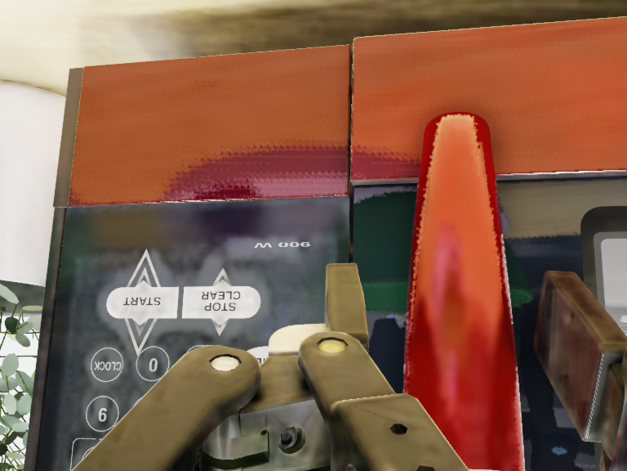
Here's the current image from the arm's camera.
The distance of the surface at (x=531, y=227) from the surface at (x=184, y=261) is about 4.2 inches.
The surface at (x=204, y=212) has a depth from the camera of 8.9 inches.
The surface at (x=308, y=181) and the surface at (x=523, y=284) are 2.8 inches apart.
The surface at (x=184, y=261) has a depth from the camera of 8.8 inches.
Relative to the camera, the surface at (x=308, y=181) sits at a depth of 8.7 inches.
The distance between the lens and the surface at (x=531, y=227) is 8.0 inches.
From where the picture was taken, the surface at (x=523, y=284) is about 7.9 inches away.
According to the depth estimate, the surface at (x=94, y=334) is 8.9 inches from the camera.
